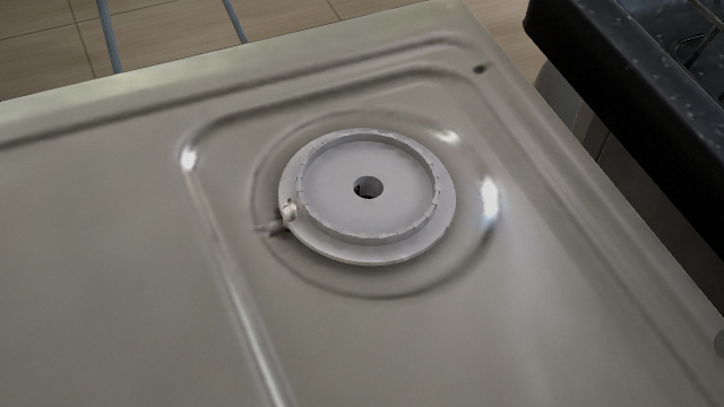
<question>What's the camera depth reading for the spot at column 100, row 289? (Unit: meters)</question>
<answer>0.320</answer>
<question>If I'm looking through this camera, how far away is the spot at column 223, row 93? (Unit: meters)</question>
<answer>0.392</answer>
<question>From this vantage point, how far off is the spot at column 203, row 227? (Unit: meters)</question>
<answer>0.343</answer>
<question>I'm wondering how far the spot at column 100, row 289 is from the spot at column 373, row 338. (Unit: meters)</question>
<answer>0.114</answer>
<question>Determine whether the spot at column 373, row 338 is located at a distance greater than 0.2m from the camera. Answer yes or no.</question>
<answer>yes</answer>
